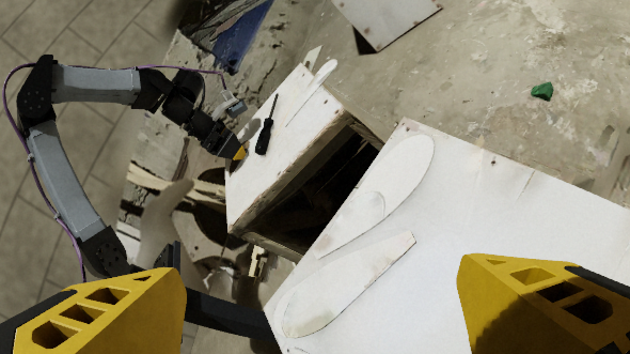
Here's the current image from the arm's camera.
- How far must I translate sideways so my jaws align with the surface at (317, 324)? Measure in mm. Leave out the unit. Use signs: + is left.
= +2
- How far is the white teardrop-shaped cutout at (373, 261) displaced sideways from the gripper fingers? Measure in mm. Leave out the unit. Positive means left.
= -53
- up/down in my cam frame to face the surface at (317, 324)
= down
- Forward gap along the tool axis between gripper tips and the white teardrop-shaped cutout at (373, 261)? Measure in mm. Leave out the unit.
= 149
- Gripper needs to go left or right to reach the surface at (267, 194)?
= left
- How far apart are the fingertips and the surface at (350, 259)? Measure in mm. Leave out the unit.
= 225
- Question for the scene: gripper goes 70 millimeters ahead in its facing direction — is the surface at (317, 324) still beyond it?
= Yes
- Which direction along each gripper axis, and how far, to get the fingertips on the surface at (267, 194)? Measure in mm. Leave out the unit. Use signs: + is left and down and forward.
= [+84, +198, +387]
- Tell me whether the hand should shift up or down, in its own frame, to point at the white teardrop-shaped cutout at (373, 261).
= down
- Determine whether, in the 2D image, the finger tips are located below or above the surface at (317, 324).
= Above
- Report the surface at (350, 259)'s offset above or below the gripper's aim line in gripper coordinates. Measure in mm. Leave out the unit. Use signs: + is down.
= +147
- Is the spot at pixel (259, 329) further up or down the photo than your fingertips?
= Down
